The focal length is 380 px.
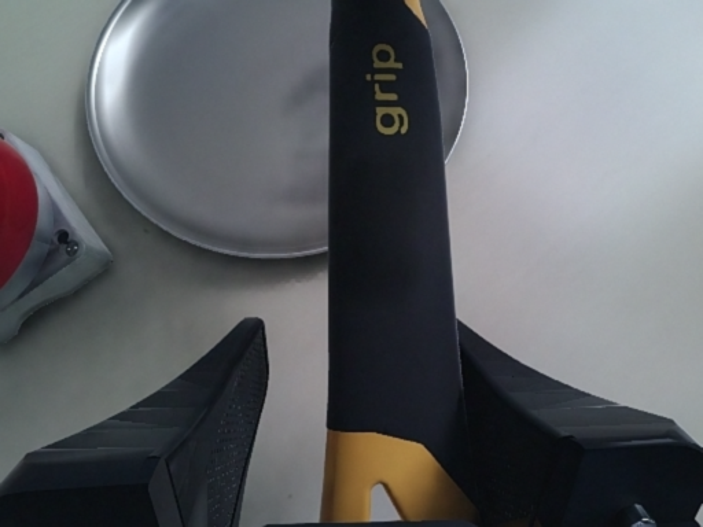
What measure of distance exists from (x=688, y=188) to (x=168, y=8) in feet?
1.015

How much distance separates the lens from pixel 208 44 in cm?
22.2

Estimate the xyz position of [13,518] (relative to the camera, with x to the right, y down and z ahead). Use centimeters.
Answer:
(-4.2, 3.2, 4.7)

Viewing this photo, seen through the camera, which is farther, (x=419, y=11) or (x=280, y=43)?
(x=280, y=43)

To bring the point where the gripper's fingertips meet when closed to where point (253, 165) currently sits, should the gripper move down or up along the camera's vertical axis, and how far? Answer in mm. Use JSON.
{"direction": "up", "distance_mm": 77}

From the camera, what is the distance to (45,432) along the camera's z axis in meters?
0.174

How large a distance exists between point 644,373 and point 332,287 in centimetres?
17.9

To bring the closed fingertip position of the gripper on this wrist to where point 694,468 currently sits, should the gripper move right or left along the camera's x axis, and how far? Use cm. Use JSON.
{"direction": "right", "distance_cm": 5.1}

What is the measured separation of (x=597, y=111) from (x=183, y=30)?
244 millimetres

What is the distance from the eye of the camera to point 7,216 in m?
0.146

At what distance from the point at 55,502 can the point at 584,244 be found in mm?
221

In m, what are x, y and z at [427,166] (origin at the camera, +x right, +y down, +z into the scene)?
(0.019, -0.024, 0.094)

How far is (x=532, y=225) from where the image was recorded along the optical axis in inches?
7.85

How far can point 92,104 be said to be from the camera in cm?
19.6

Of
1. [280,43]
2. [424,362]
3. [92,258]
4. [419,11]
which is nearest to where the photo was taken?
[424,362]

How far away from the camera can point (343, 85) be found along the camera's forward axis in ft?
0.328

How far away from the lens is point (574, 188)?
0.205 metres

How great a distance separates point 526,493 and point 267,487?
0.459 ft

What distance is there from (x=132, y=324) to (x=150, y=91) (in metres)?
0.130

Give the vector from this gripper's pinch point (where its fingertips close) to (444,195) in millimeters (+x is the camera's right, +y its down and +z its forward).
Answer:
(25, -41, -27)

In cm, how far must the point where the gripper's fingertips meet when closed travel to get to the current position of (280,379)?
7.3

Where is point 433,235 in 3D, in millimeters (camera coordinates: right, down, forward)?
(19, -7, 90)

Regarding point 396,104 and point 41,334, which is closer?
point 396,104

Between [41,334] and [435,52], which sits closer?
[41,334]

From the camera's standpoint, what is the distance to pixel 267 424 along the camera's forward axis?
0.176 m

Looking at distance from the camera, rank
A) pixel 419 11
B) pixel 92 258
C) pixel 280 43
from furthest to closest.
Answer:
1. pixel 280 43
2. pixel 92 258
3. pixel 419 11

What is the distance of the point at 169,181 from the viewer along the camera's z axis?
200 mm
